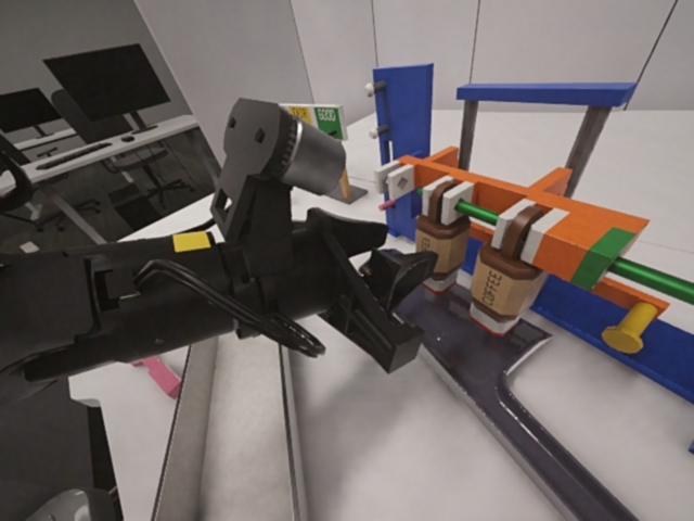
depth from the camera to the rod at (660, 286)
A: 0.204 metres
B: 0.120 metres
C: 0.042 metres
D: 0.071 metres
B
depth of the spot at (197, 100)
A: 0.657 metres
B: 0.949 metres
A
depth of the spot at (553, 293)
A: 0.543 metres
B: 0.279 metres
B
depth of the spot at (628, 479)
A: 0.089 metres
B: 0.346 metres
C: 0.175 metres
C
